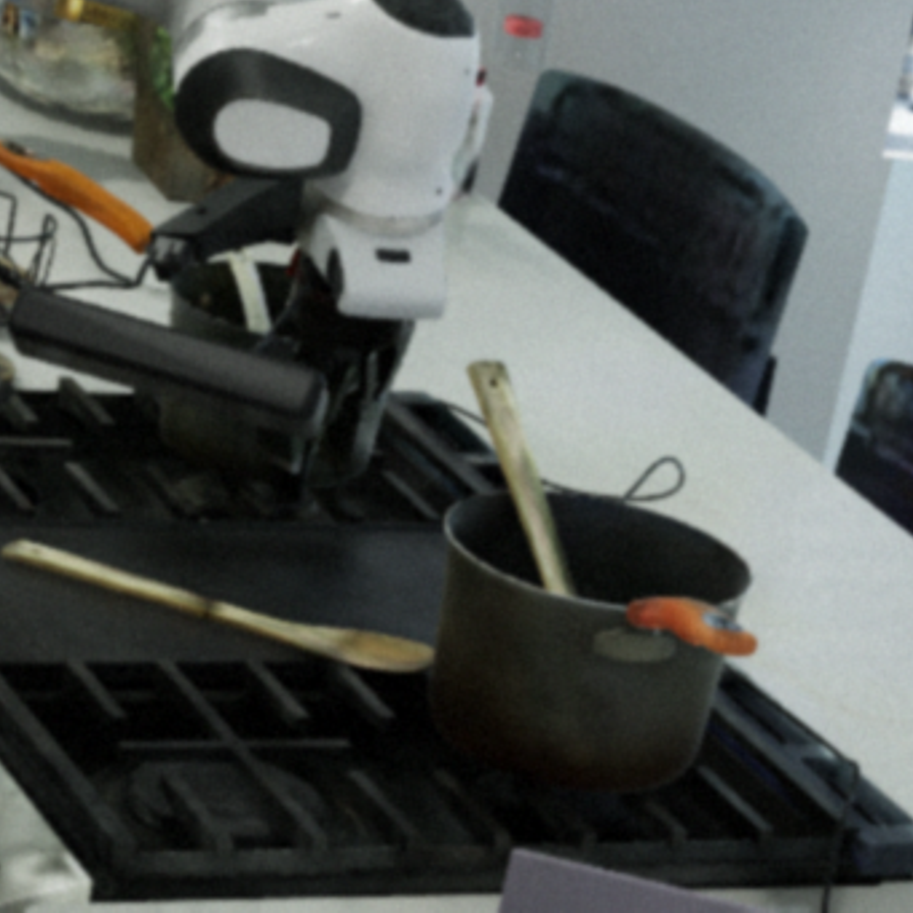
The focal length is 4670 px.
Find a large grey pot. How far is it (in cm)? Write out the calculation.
Position in the image: (617, 724)
Edge pixels: (437, 628), (725, 656)
Size in the image = √((725 - 437)² + (656 - 628)²) = 289 px
Real size ≈ 17.6 cm
Depth = focal length × real size / size in the image = 4670 × 17.6 / 289 = 284.4 cm
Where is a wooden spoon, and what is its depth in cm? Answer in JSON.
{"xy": [384, 654], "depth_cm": 296.2}
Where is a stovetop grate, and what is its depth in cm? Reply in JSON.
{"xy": [461, 858], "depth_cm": 272.4}
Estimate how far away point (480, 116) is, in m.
4.107
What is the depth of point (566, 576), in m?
2.894
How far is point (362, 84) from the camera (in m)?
2.748
